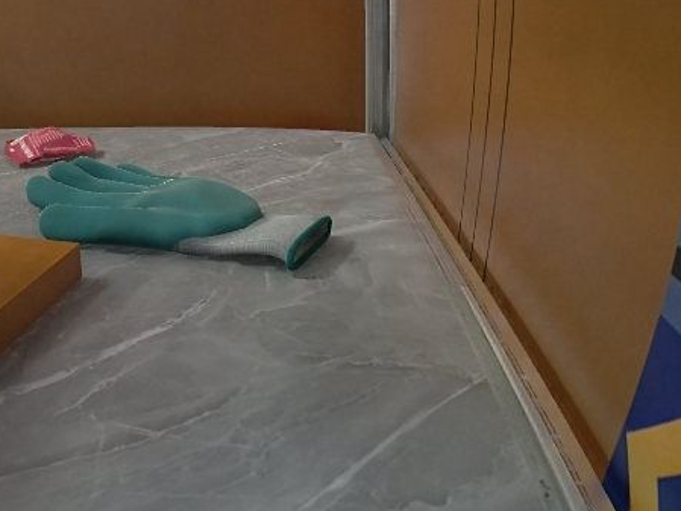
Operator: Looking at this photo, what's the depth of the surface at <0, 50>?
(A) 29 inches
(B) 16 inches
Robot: (A)
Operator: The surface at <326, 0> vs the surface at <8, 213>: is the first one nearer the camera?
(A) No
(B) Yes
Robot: (A)
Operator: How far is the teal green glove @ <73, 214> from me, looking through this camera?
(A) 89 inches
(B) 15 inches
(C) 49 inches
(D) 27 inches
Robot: (B)
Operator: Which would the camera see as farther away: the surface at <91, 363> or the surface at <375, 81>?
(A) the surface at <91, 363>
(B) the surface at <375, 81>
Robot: (B)
